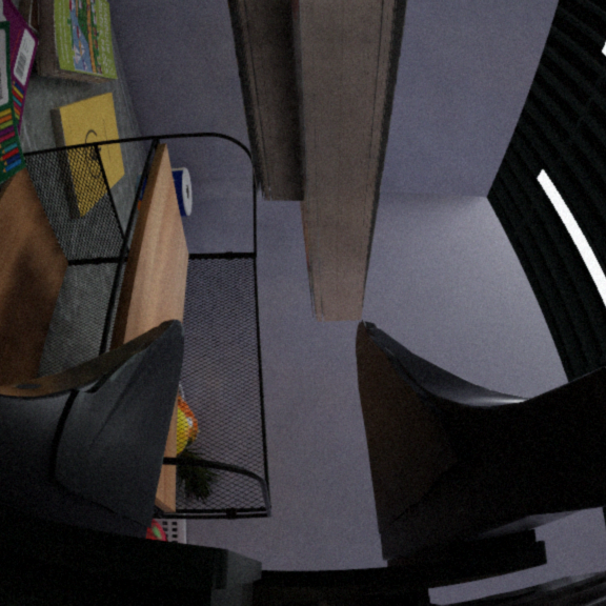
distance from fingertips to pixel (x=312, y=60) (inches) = 3.2
